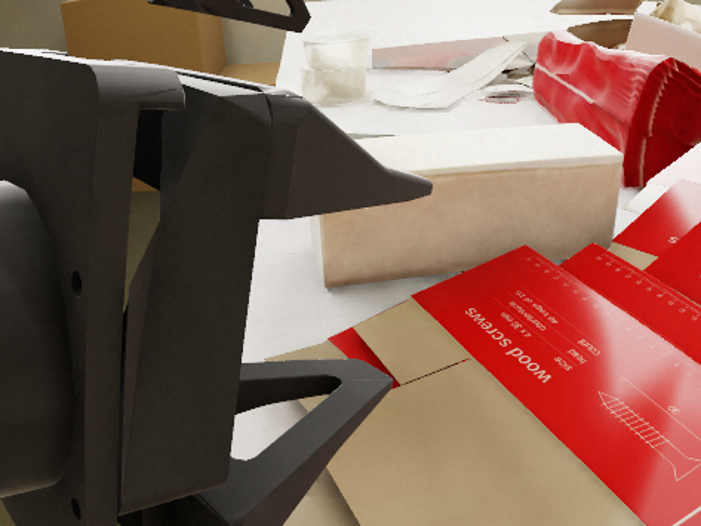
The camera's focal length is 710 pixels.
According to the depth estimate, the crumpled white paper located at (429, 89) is 37.7 inches from the camera.
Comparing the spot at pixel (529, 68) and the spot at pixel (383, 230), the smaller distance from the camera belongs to the spot at pixel (383, 230).
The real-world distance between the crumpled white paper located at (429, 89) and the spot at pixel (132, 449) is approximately 35.6 inches.
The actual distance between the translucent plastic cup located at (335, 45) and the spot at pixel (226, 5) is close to 19.4 inches.
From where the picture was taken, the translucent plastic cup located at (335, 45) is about 35.0 inches away.
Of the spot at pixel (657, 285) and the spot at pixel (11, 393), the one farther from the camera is the spot at pixel (657, 285).
